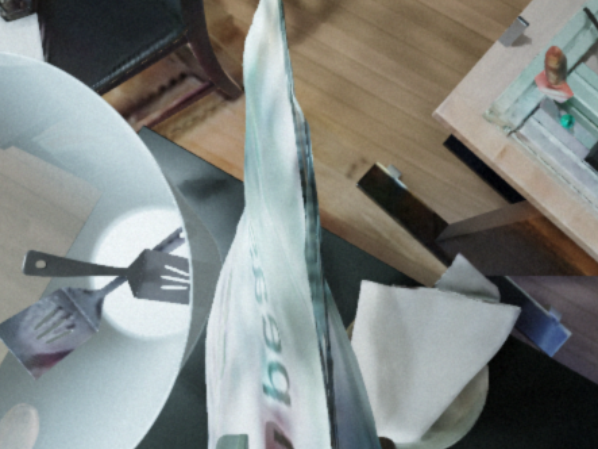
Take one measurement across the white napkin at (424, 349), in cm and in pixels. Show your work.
Physical span ≈ 15.1 cm
Edge pixels: (360, 291), (465, 386)
Span in the image = sqrt((465 - 360)^2 + (386 - 291)^2) = 142 px
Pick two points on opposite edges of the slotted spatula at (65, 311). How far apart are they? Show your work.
Physical span ≈ 5.3 cm
Edge pixels: (51, 293), (86, 339)
Span in the image = sqrt((86 - 51)^2 + (339 - 293)^2) = 58 px
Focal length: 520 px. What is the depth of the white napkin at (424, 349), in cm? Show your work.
Distance from the camera = focal length * physical span / span in the image = 520 * 15.1 / 142 = 55.3 cm
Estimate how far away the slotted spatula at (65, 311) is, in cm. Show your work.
Distance from the camera = focal length * physical span / span in the image = 520 * 5.3 / 58 = 47.5 cm
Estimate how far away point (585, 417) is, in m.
0.609
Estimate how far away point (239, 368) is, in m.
0.147
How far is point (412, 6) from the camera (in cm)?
141.4
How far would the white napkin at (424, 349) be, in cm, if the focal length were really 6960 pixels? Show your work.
Distance from the camera = focal length * physical span / span in the image = 6960 * 15.1 / 142 = 740.1 cm
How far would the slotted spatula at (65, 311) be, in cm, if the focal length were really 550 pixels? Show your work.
Distance from the camera = focal length * physical span / span in the image = 550 * 5.3 / 58 = 50.3 cm
